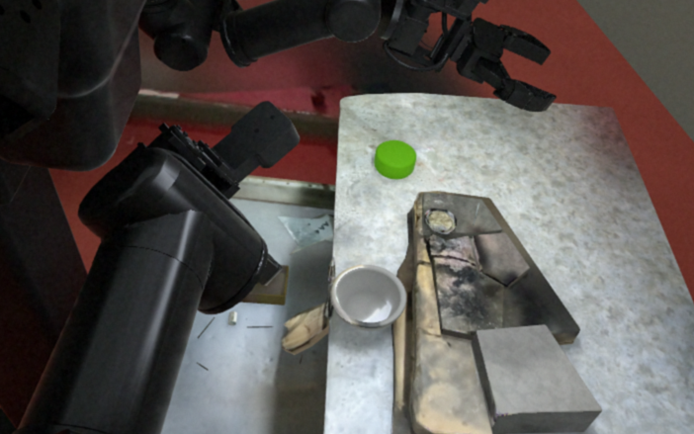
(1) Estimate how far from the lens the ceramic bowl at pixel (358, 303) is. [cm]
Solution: It's 77.2 cm away.
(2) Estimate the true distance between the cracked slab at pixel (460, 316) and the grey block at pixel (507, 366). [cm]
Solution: Roughly 8.0 cm.
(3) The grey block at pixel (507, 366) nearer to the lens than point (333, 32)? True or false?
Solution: True
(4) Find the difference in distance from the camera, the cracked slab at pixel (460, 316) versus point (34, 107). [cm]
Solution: By about 38.1 cm.
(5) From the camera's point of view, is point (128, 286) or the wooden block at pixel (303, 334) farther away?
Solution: The wooden block at pixel (303, 334) is the farther one.
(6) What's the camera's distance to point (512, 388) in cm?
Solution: 66.6 cm.
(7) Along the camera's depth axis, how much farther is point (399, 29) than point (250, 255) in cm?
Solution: 41.7 cm farther.
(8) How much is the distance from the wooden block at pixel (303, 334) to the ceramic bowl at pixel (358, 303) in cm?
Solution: I get 8.1 cm.
